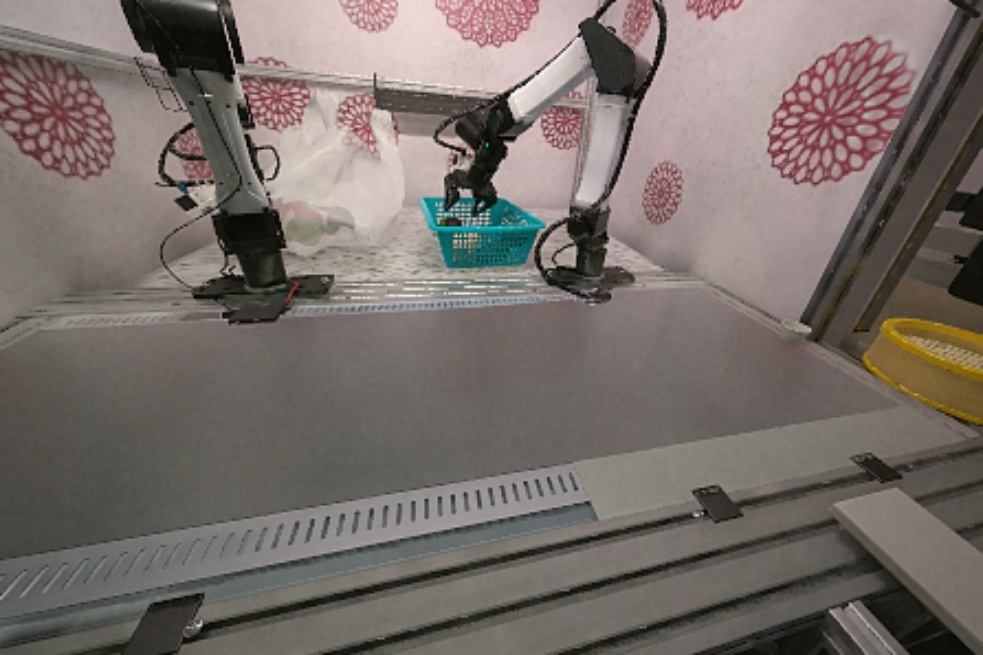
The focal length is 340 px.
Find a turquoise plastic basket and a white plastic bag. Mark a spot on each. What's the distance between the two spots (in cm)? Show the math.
Turquoise plastic basket: pixel (445, 245), depth ≈ 72.0 cm
White plastic bag: pixel (330, 174), depth ≈ 74.7 cm
Offset in the image plane ≈ 30.3 cm
Depth offset = 74.7 - 72.0 = 2.7 cm
Straight-line distance = √(offset in the image plane² + depth offset²) = √(30.3² + 2.7²) = 30.4 cm
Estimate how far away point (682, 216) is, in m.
0.892
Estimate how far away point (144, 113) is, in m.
0.743
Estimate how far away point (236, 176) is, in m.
0.477
